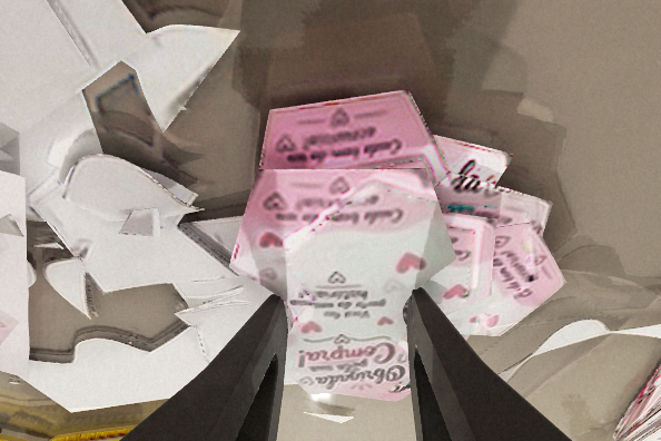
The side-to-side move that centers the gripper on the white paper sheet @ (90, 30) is 1.8 inches left.
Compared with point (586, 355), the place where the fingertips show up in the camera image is higher.
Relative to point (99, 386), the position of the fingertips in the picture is higher.
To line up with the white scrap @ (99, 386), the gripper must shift left.
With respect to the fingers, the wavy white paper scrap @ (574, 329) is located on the right.
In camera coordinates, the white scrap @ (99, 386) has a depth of 6.1 inches.
